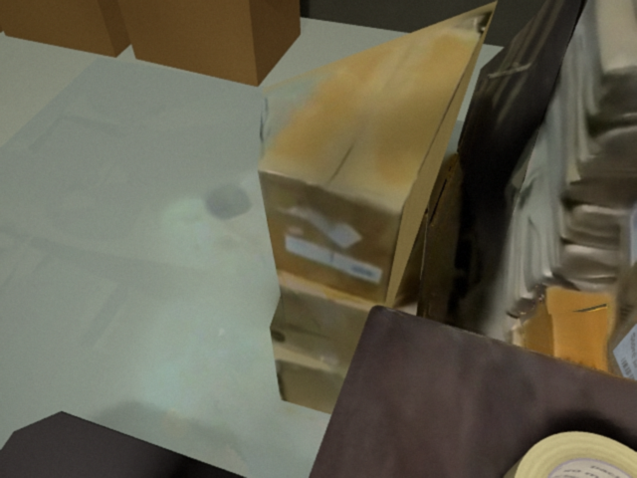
Determine the additional camera distance of the spot at pixel [284, 314] over the carton at [319, 160]. [centimeters]
=> 30.5
Quick check: how far is the spot at pixel [284, 314] from the carton at [319, 160]? [centimeters]
=> 40.6
At what distance from the camera does the spot at pixel [330, 404] appear? [centimeters]
=> 118.8
Depth estimate for the spot at pixel [362, 239], please. [centimeters]
=> 72.2
